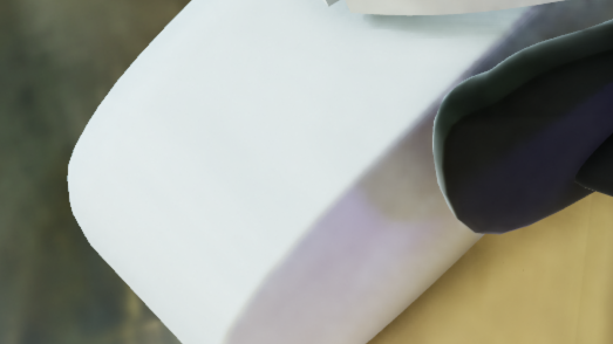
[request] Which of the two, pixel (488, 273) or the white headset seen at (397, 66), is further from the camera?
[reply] pixel (488, 273)
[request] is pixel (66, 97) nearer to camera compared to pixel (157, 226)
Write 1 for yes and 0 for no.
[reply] 0
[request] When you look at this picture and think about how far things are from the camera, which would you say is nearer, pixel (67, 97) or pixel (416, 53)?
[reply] pixel (416, 53)
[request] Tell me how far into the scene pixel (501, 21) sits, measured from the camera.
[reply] approximately 42.8 cm
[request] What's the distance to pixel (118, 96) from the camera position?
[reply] approximately 45.1 cm
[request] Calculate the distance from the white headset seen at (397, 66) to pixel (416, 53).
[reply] approximately 0.5 cm
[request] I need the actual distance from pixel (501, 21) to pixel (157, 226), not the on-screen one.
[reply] approximately 8.9 cm
